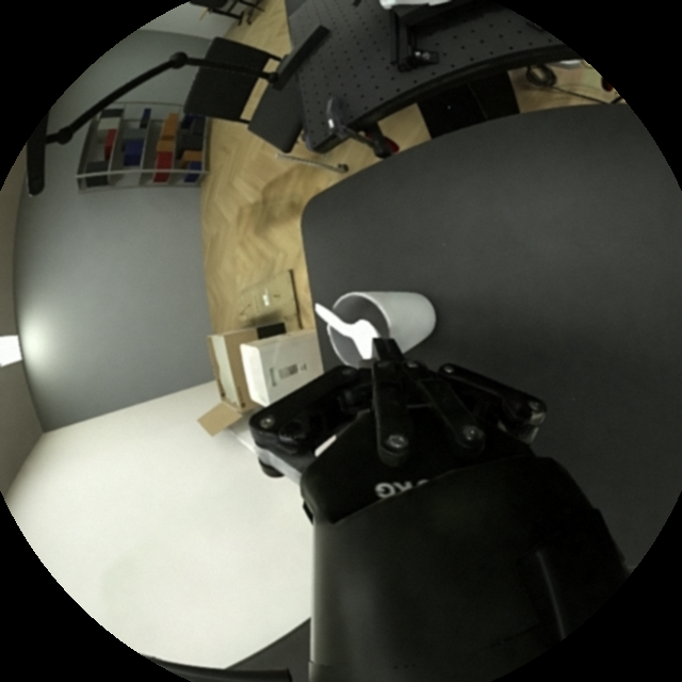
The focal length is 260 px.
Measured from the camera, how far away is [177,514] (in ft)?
2.857

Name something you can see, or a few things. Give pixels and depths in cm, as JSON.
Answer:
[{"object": "white plastic spoon", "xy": [368, 333], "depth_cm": 20.1}]

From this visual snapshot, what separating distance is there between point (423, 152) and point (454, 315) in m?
0.233

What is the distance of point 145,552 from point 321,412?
4.241 feet

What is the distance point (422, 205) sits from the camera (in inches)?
11.91

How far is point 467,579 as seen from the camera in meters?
0.021

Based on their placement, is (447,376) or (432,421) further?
(447,376)

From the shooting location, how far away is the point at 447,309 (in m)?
0.317

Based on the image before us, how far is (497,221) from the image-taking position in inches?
9.54

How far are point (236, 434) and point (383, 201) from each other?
5.690 ft

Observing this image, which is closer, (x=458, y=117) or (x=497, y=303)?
(x=497, y=303)

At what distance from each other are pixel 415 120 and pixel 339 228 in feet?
3.418

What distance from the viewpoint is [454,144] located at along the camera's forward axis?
24.3 centimetres

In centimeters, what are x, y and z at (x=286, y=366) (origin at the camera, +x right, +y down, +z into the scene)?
(-29.7, 13.5, 136.2)

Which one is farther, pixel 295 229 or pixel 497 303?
pixel 295 229

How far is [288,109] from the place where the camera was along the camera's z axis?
79.7 cm

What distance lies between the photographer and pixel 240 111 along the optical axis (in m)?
0.918

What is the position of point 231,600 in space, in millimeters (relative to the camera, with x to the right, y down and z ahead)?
(-362, 861, 479)
